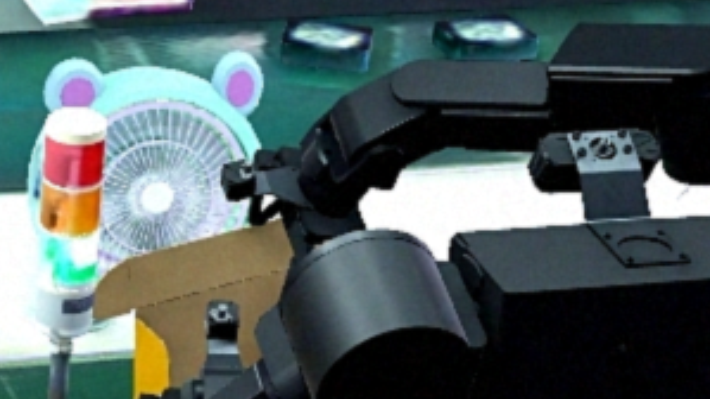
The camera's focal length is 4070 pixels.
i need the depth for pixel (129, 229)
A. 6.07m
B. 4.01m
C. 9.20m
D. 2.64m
B.
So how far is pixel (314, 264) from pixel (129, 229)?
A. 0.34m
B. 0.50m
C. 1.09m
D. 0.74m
C.
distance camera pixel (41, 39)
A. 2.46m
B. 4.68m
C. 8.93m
B.
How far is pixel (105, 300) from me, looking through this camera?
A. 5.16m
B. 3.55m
B.
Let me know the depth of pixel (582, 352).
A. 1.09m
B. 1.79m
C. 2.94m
C.
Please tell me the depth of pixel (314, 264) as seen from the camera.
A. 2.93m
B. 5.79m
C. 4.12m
A.
